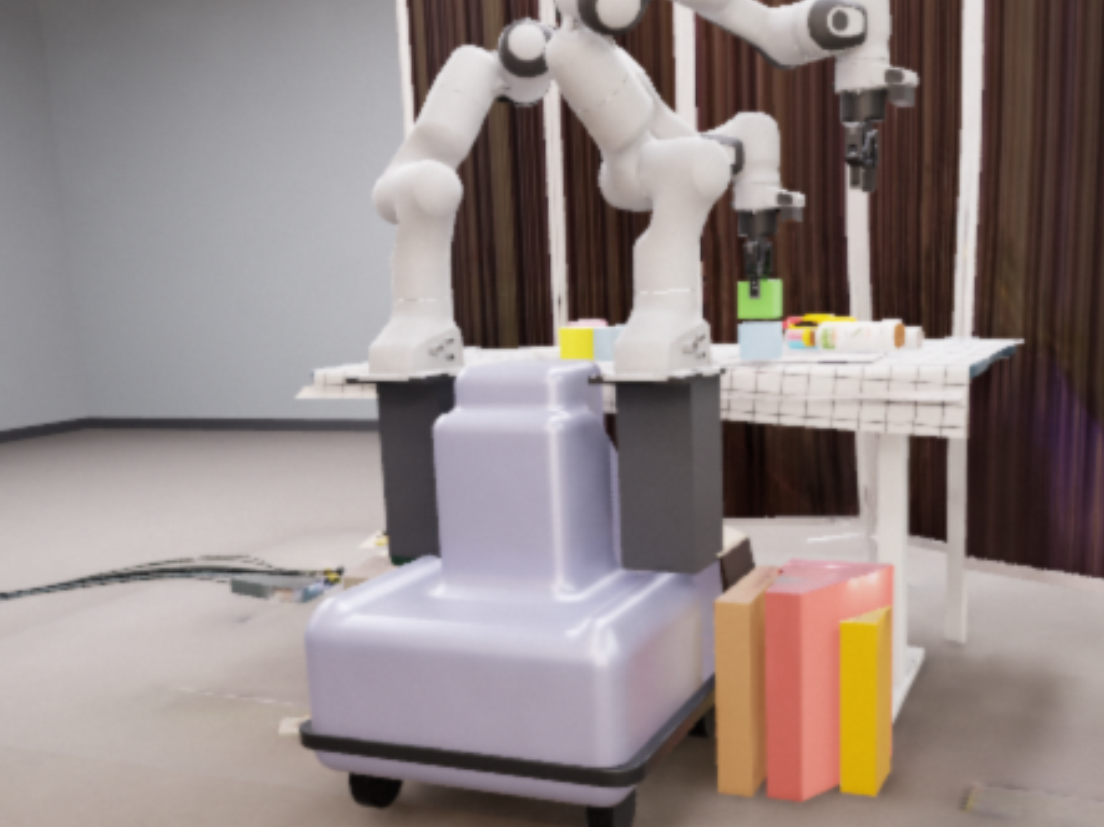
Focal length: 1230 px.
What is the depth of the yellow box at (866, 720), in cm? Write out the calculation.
True size ≈ 31.9 cm
Endpoints: (866, 612), (866, 794)
Size in pixels = 794 - 612 = 182 px
Depth = focal length * true size / size in pixels = 1230 * 31.9 / 182 = 215.6 cm
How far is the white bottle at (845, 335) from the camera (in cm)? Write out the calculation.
True size ≈ 20.1 cm
Endpoints: (809, 335), (904, 335)
Size in pixels = 904 - 809 = 95 px
Depth = focal length * true size / size in pixels = 1230 * 20.1 / 95 = 260.2 cm
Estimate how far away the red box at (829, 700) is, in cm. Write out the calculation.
True size ≈ 40.0 cm
Endpoints: (829, 561), (829, 786)
Size in pixels = 786 - 561 = 225 px
Depth = focal length * true size / size in pixels = 1230 * 40.0 / 225 = 218.7 cm
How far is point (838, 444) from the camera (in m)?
3.389
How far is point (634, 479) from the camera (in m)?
2.133
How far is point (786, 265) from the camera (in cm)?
322.6
